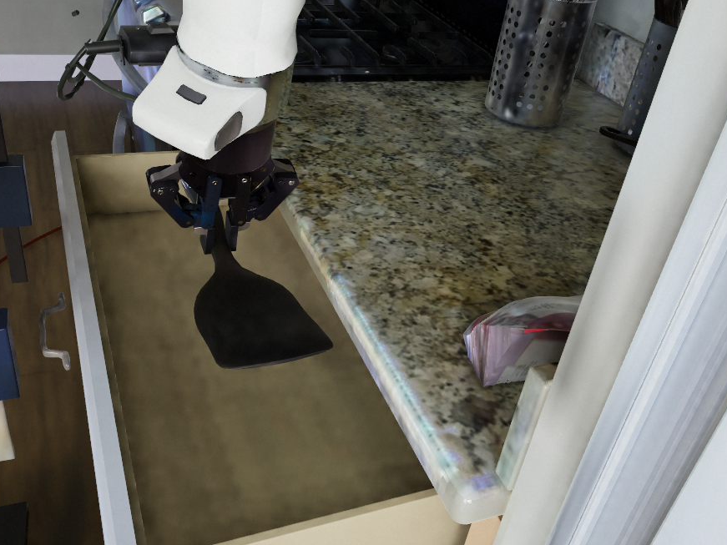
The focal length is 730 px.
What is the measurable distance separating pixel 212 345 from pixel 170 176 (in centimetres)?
15.2

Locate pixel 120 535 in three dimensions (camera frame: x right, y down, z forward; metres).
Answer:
(-0.167, 0.181, 0.505)

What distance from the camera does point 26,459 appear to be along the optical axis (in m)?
1.577

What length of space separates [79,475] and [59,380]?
30.4 centimetres

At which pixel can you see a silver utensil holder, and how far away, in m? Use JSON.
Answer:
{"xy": [517, 46], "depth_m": 1.018}

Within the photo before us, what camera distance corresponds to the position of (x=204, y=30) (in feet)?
1.654

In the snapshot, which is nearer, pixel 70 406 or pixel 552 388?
pixel 552 388

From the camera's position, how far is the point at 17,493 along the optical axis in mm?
1505

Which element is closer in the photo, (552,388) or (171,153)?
(552,388)

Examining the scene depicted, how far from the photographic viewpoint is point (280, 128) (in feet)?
3.131

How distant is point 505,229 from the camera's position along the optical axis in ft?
2.659

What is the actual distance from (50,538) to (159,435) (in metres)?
0.887

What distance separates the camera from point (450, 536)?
642 millimetres

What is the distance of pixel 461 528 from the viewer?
641 millimetres

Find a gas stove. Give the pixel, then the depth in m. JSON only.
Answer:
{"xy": [451, 35], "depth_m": 1.335}

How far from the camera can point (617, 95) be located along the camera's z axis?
120.4cm

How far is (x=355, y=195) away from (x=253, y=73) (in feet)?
1.059

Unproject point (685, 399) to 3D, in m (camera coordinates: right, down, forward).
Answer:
(0.149, 0.059, 0.336)
